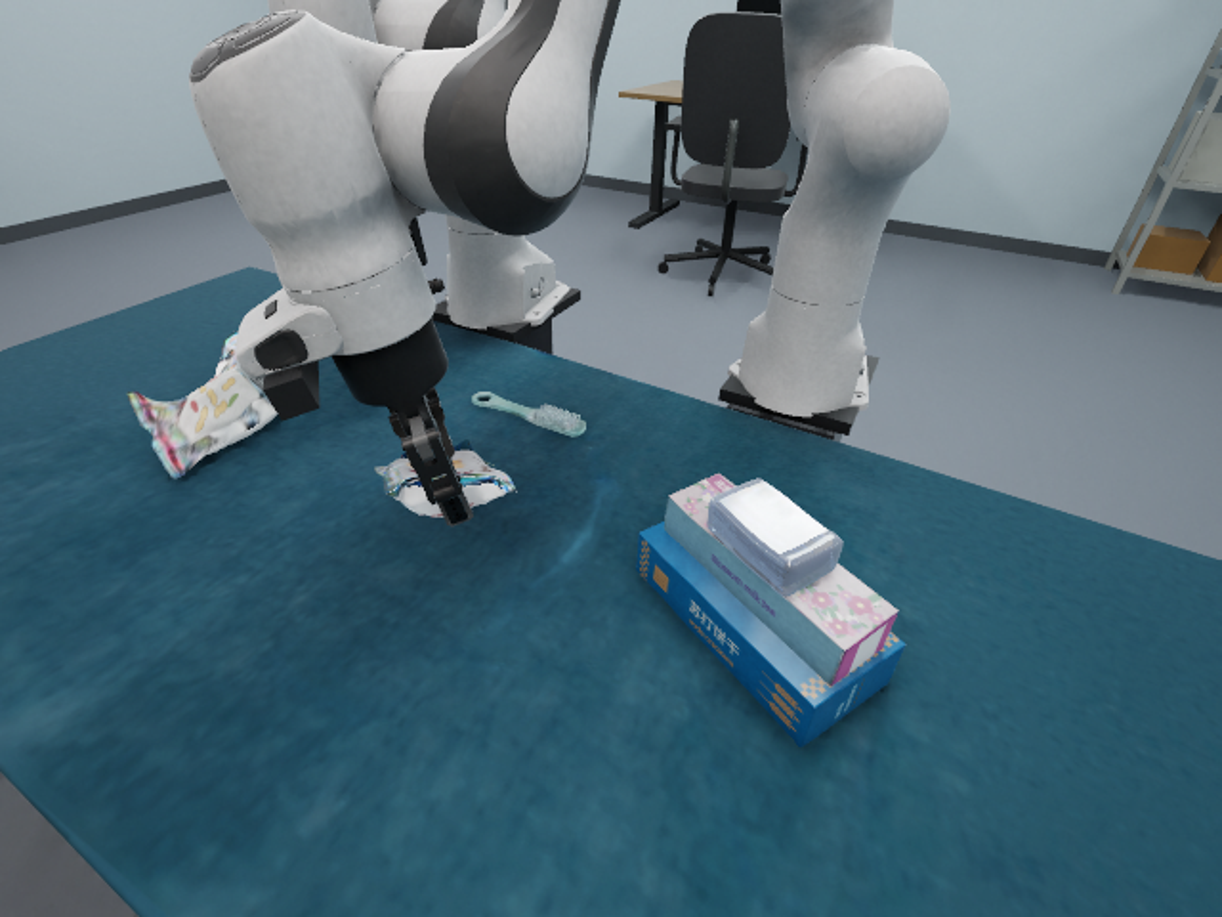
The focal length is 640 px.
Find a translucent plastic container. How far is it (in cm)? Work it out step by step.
Location: (785, 562)
Edge pixels: (723, 491), (821, 576)
Apparent size = sqrt((821 - 723)**2 + (576 - 491)**2) = 130 px
Actual size ~ 9.5 cm
Distance from the camera = focal length * actual size / apparent size = 640 * 9.5 / 130 = 46.8 cm
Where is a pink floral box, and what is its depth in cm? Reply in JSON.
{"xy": [825, 619], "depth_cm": 43.8}
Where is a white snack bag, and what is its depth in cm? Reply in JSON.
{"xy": [178, 436], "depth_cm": 68.8}
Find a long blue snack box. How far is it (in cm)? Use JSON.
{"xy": [823, 705], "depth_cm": 43.4}
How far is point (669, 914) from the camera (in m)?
0.37
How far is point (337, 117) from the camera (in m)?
0.35
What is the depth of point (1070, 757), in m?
0.45
